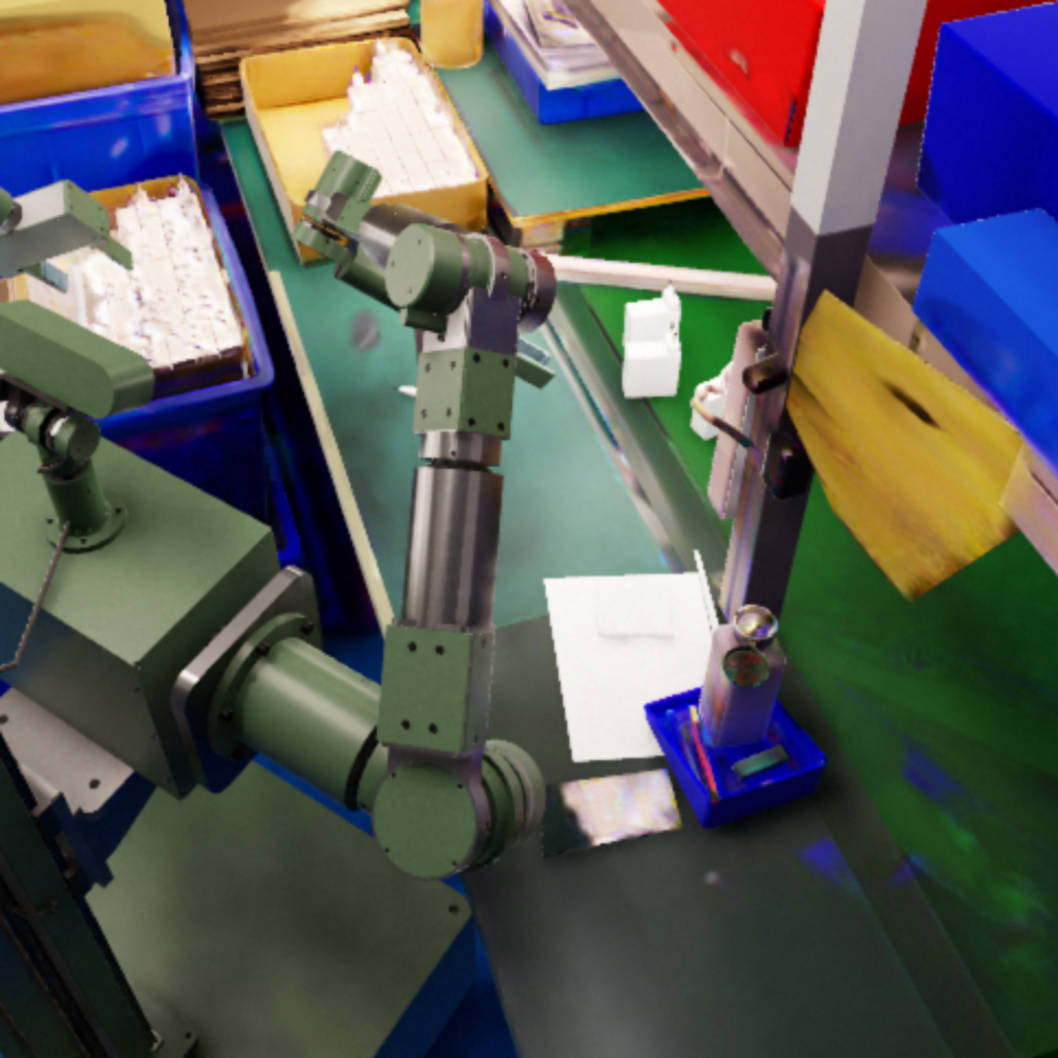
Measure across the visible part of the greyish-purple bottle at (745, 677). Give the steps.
Physical size ≈ 6.6 cm
Edge pixels: (705, 669), (779, 685)
Size in the image = sqrt((779 - 705)^2 + (685 - 669)^2) = 76 px
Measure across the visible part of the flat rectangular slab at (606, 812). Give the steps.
Physical size ≈ 5.8 cm
Edge pixels: (599, 778), (613, 843)
Size in the image = sqrt((613 - 599)^2 + (843 - 778)^2) = 66 px
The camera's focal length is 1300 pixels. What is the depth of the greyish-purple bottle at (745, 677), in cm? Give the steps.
Depth = focal length * physical size / size in the image = 1300 * 6.6 / 76 = 112.9 cm
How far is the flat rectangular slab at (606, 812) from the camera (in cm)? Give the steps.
Depth = focal length * physical size / size in the image = 1300 * 5.8 / 66 = 114.2 cm
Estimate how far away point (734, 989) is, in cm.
100.1
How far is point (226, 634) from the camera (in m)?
1.01
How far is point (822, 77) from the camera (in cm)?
85.1
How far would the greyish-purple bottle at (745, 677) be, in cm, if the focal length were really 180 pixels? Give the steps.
Depth = focal length * physical size / size in the image = 180 * 6.6 / 76 = 15.6 cm
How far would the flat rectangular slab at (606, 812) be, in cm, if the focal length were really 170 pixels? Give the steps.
Depth = focal length * physical size / size in the image = 170 * 5.8 / 66 = 14.9 cm
